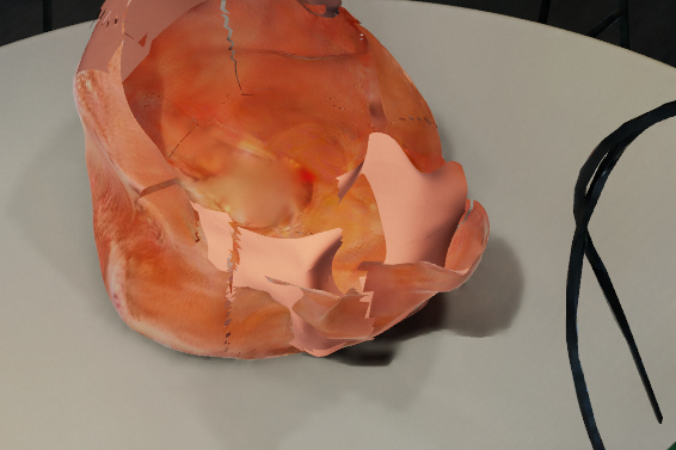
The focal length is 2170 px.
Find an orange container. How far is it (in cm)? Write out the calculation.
Pixel: (237, 211)
Edge pixels: (93, 231), (397, 62)
Size in the image = sqrt((397 - 93)^2 + (231 - 62)^2) = 348 px
Physical size: about 20.0 cm
Distance = focal length * physical size / size in the image = 2170 * 20.0 / 348 = 124.7 cm
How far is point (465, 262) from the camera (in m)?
1.168
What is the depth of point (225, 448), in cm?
117.7
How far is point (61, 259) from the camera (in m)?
1.263
